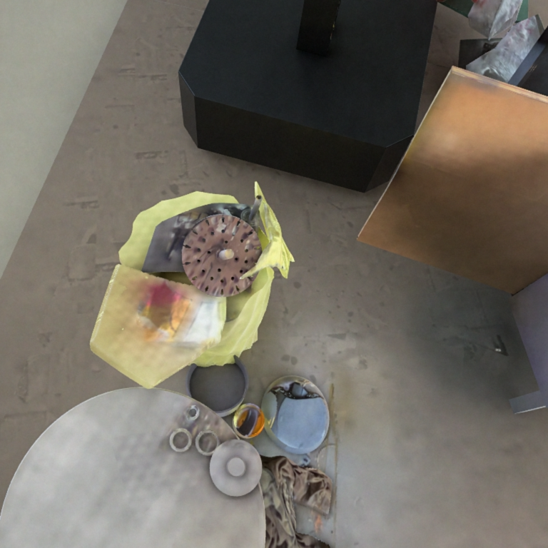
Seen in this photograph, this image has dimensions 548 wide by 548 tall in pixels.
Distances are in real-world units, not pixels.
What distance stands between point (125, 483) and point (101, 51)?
1.352 metres

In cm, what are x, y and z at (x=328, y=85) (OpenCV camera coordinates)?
(13.8, -47.8, 129.4)

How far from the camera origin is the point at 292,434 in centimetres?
116.0

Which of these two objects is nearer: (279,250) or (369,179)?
(279,250)

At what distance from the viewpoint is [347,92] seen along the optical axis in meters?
1.291

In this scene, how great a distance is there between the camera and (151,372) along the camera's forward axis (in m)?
0.705

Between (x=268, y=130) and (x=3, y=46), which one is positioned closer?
(x=268, y=130)

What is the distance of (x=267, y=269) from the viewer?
86.7 centimetres

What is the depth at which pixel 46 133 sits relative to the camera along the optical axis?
1457 millimetres

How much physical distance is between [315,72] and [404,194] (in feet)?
1.669

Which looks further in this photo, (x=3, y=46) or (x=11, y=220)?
(x=3, y=46)

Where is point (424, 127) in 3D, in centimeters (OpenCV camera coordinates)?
(23.9, -23.2, 80.9)

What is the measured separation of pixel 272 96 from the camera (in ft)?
4.144

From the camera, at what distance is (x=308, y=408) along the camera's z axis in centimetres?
118.4

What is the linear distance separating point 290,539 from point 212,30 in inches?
48.65

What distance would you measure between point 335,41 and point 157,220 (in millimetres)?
796

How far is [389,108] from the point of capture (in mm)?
1284
